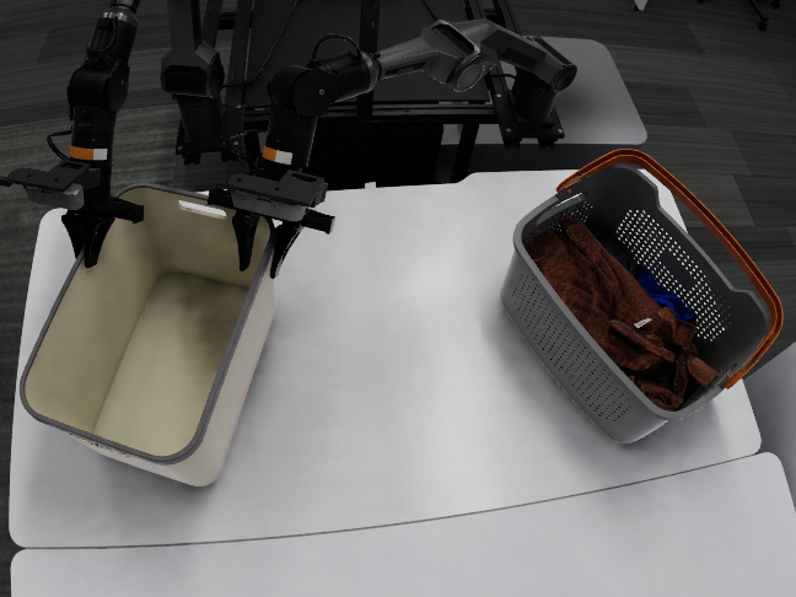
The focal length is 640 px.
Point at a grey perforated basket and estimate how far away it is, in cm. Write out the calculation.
Position in the image: (603, 184)
Edge pixels: (546, 368), (720, 222)
Apparent span = √((720 − 546)² + (368 − 222)²) = 227 px
Real span ≈ 34.1 cm
Distance = focal length × real span / apparent span = 640 × 34.1 / 227 = 96.1 cm
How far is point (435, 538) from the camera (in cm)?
83.5
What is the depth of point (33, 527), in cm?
74.6
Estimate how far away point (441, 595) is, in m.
0.799
